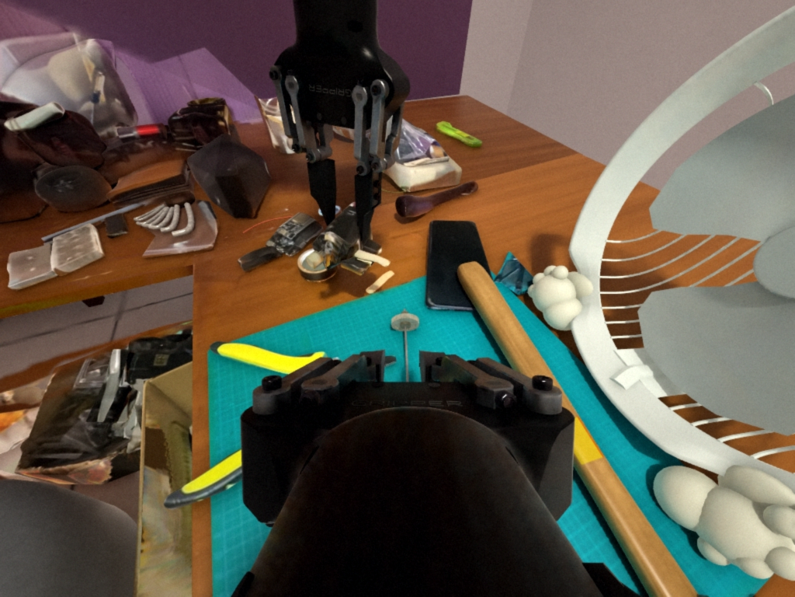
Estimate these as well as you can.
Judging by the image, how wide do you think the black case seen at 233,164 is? Something like 124 mm.
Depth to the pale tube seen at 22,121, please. The depth is 398 mm.
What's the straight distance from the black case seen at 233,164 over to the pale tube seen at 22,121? About 288 mm.
